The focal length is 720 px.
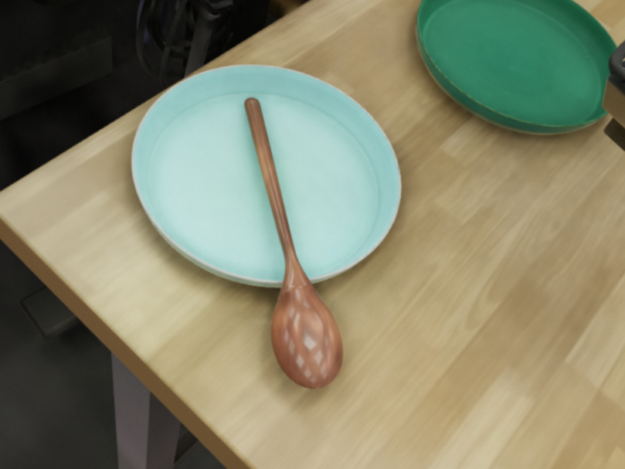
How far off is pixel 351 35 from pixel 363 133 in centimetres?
11.6

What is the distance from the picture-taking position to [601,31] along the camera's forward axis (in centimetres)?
64.8

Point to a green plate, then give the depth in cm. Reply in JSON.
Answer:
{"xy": [487, 23], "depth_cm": 65.0}

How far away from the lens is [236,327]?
1.457ft

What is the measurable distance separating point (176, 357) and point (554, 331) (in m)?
0.251

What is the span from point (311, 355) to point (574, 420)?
0.178 m

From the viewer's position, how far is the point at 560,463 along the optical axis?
441mm

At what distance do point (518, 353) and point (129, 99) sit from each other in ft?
3.786

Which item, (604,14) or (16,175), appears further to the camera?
(16,175)

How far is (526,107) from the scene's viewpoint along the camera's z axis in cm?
60.0

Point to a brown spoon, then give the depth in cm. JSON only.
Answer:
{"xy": [307, 353], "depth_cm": 40.8}

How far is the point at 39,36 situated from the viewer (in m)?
1.293

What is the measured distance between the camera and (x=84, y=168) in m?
0.483

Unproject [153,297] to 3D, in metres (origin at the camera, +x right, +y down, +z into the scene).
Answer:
(-0.098, 0.039, 0.443)

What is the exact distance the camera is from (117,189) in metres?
0.479

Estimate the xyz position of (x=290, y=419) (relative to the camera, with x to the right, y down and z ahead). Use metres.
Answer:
(-0.013, 0.107, 0.421)

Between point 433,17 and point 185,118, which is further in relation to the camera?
point 433,17

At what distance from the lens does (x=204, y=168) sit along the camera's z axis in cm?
50.0

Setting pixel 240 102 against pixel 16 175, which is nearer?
pixel 240 102
